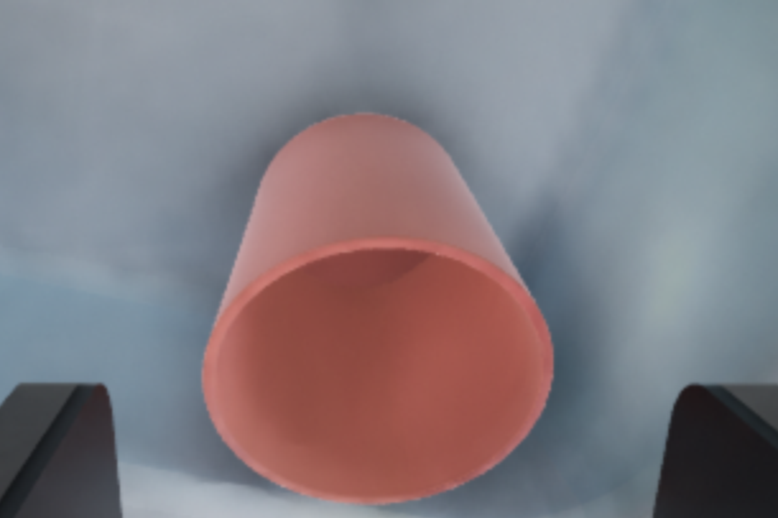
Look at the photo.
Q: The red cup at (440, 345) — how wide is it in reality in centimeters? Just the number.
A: 4.1
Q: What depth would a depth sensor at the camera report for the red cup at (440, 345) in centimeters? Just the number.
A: 13.3
